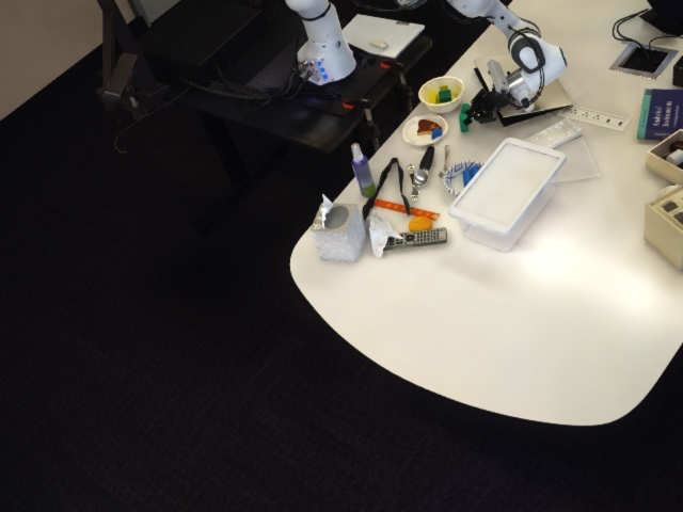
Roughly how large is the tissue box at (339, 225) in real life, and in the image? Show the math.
Physical span ≈ 18.0 cm
Endpoints: (330, 261), (346, 203)
Span in pixels = √((346 − 330)² + (261 − 203)²) = 60 px
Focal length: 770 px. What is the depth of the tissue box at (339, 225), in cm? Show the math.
Depth = focal length × physical span / span in pixels = 770 × 18.0 / 60 = 231.0 cm
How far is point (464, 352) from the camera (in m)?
1.96
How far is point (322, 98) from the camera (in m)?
2.53
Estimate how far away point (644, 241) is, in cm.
204.6
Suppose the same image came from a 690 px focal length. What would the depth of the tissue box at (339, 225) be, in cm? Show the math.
Depth = focal length × physical span / span in pixels = 690 × 18.0 / 60 = 207.0 cm
